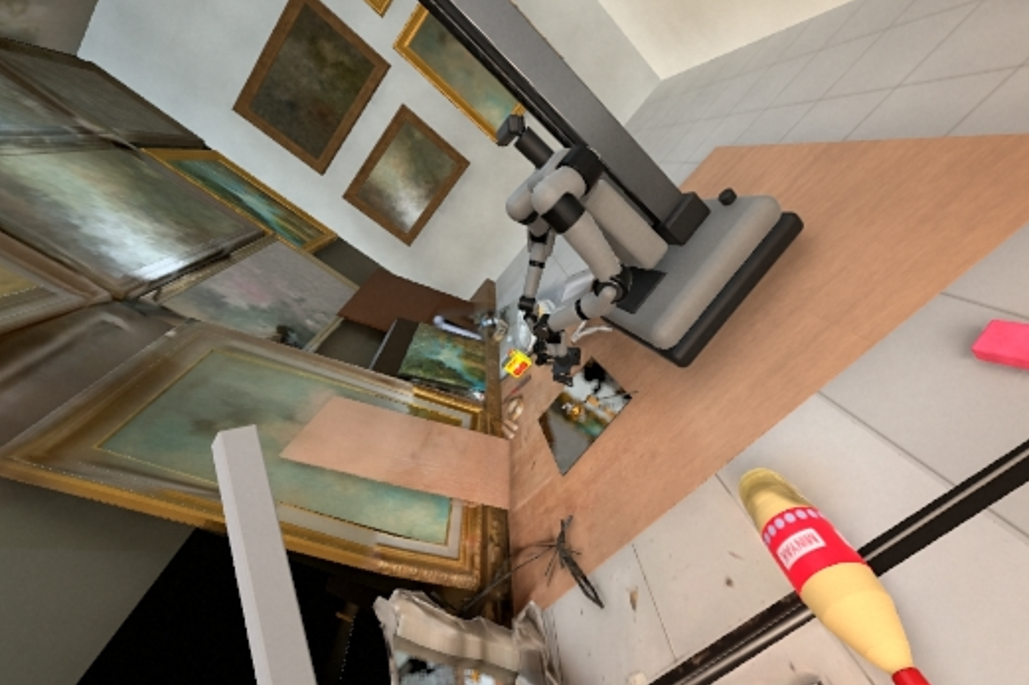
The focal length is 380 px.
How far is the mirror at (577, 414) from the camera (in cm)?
137.4
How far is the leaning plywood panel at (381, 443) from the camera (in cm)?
137.0
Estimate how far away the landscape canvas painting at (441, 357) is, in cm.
210.7
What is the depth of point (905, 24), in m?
1.190
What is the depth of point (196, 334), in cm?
144.3
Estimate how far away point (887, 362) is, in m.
0.702
